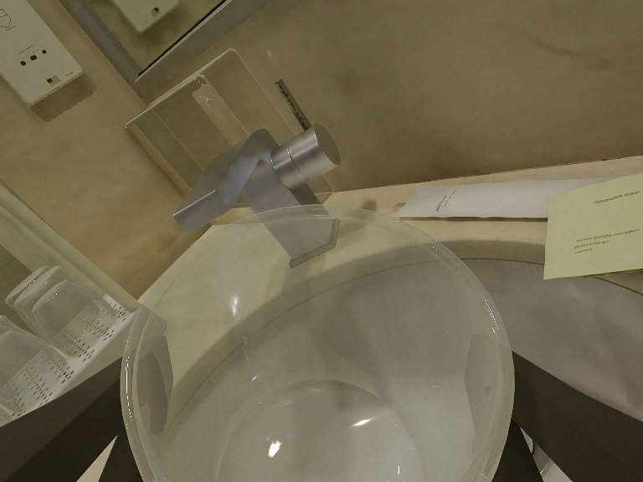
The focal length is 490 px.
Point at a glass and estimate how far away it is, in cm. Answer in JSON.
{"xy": [52, 294], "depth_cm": 51.2}
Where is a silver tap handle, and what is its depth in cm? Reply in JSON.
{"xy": [315, 143], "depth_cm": 41.5}
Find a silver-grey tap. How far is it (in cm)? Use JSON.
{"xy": [249, 167], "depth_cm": 39.5}
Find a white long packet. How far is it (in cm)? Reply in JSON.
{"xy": [492, 202], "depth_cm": 35.4}
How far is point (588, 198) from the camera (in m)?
0.289
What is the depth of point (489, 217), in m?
0.360
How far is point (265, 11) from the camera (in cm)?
42.7
